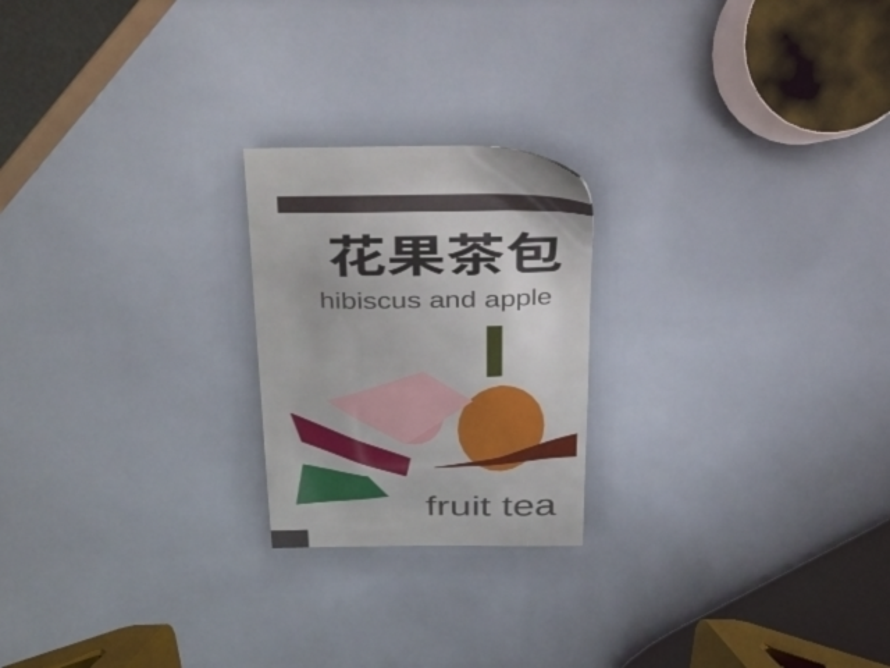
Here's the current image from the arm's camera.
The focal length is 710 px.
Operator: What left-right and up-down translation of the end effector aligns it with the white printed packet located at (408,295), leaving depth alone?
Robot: Slide 0.6 centimeters to the left and 2.2 centimeters up.
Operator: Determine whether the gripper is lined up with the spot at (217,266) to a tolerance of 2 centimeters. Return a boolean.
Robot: false
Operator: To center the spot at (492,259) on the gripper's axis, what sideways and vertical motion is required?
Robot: 1.1 centimeters to the right and 2.9 centimeters up, then it's aligned.
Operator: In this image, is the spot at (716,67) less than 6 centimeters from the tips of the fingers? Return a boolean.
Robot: false
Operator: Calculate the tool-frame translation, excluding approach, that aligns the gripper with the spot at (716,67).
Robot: The sideways and vertical offset from the gripper's axis to the spot at (716,67) is 5.3 centimeters to the right and 6.5 centimeters up.
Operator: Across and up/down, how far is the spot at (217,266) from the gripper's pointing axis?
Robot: Aligning the claw with the spot at (217,266) in the gripper's frame takes 4.7 centimeters to the left and 2.6 centimeters up.
